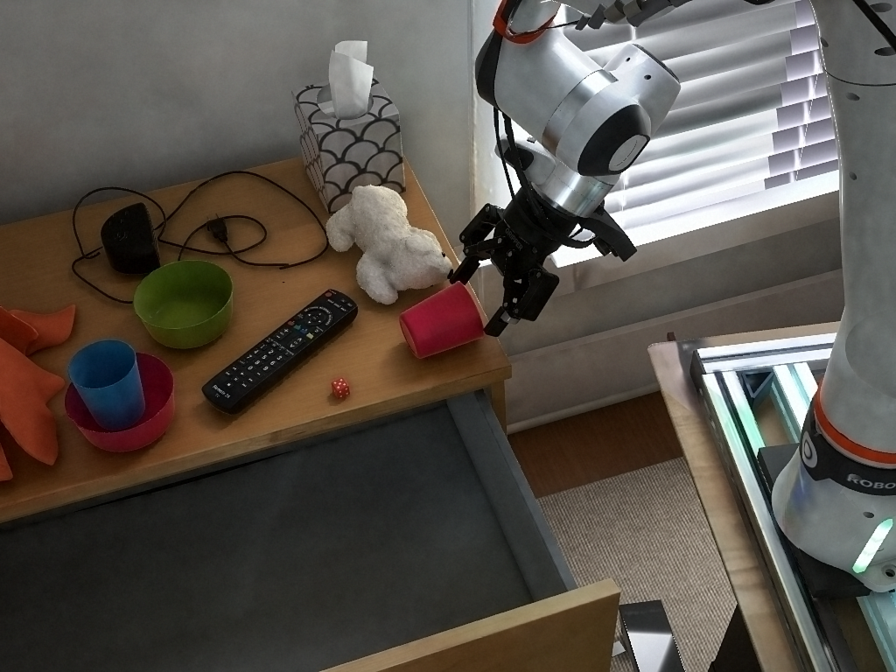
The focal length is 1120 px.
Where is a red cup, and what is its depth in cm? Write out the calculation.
Position in the image: (420, 324)
Endpoints: (429, 296), (451, 348)
Span in the image = √((451 - 429)² + (348 - 296)²) = 56 px
Real span ≈ 6.5 cm
Depth = focal length · real span / span in the image = 1120 · 6.5 / 56 = 130.0 cm
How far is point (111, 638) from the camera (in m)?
1.34
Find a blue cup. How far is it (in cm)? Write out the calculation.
Position in the image: (108, 391)
Endpoints: (97, 341), (115, 430)
Span in the image = √((115 - 97)² + (430 - 341)²) = 91 px
Real span ≈ 10.0 cm
Depth = focal length · real span / span in the image = 1120 · 10.0 / 91 = 123.1 cm
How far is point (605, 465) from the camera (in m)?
2.16
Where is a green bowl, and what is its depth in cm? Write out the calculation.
Position in the image: (196, 293)
Endpoints: (133, 304), (232, 304)
Span in the image = 232 - 133 = 99 px
Real span ≈ 11.9 cm
Depth = focal length · real span / span in the image = 1120 · 11.9 / 99 = 134.6 cm
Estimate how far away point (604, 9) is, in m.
0.77
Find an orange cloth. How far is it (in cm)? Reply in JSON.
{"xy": [29, 337], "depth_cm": 131.2}
